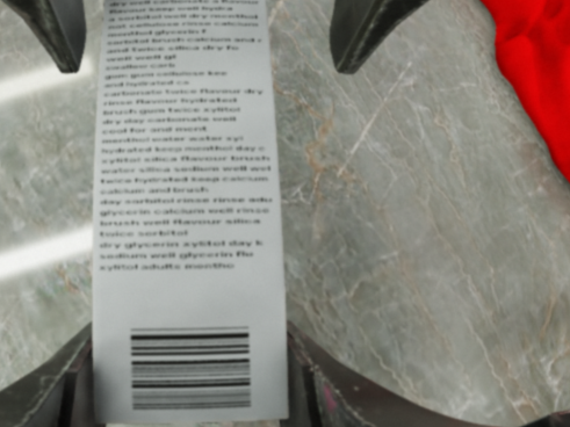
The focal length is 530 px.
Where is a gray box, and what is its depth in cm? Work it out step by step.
Position in the image: (187, 346)
Endpoints: (95, 143), (277, 138)
Span in pixels = √((277 - 95)² + (143 - 138)²) = 182 px
Physical span ≈ 4.3 cm
Depth = focal length · physical span / span in pixels = 530 · 4.3 / 182 = 12.5 cm
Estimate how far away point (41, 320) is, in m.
0.250
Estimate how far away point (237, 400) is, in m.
0.113
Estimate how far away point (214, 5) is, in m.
0.126
